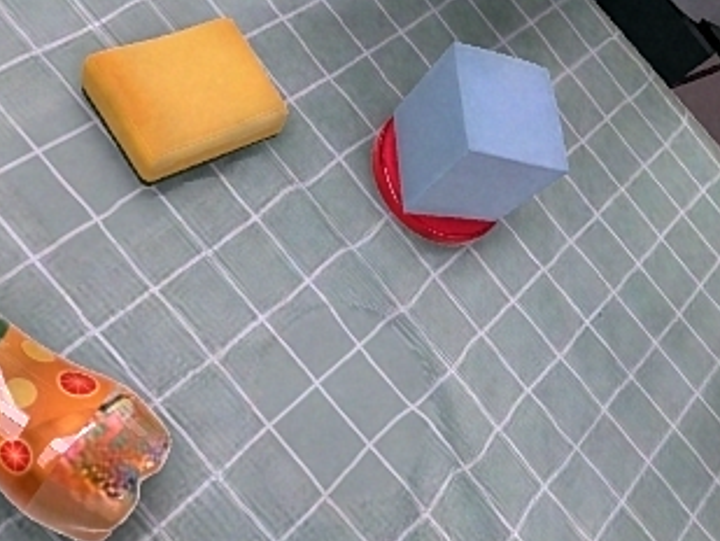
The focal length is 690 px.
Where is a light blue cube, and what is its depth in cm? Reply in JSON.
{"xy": [462, 113], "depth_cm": 37.5}
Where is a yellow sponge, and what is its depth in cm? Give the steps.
Position in the image: (171, 106)
Edges: (104, 127), (260, 64)
Span in the image = √((260 − 104)² + (127 − 64)²) = 168 px
Real span ≈ 9.5 cm
Depth = focal length × real span ÷ span in the image = 690 × 9.5 ÷ 168 = 39.0 cm
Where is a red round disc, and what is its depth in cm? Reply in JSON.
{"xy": [446, 236], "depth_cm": 43.6}
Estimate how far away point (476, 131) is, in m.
0.373
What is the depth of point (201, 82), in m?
0.375
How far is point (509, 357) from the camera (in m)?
0.444
